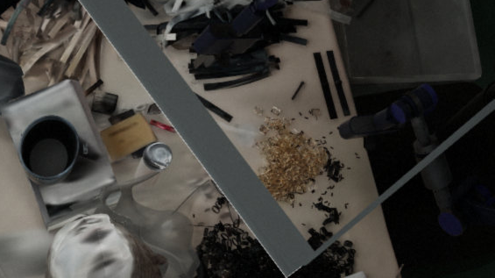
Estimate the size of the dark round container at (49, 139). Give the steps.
Actual size ≈ 16.9 cm
Edges: (32, 181), (63, 118)
Size in pixels = √((63 − 32)² + (181 − 118)²) = 70 px
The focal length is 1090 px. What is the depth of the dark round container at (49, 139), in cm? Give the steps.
Distance = focal length × actual size ÷ size in pixels = 1090 × 16.9 ÷ 70 = 263.2 cm
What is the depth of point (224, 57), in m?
2.752
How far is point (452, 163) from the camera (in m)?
3.161
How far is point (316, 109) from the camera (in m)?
3.034
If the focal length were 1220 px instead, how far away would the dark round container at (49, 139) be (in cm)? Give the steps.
Distance = focal length × actual size ÷ size in pixels = 1220 × 16.9 ÷ 70 = 294.5 cm
